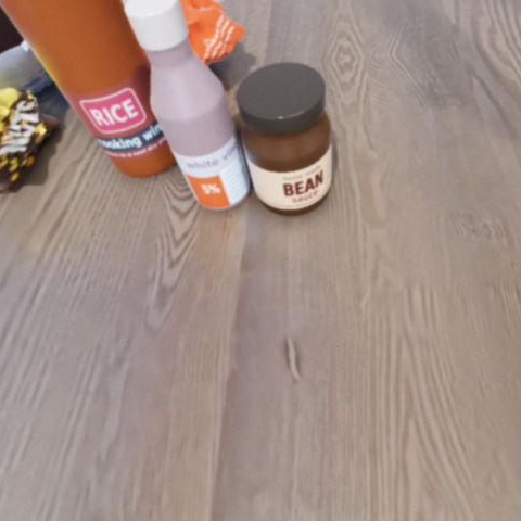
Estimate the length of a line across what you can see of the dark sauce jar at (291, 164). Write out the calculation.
Real span ≈ 5.6 cm
Edges: (249, 171), (330, 159)
Apparent span = √((330 − 249)² + (171 − 159)²) = 82 px
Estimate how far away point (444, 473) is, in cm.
18.2
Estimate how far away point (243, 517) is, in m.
0.182
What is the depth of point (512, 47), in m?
0.349
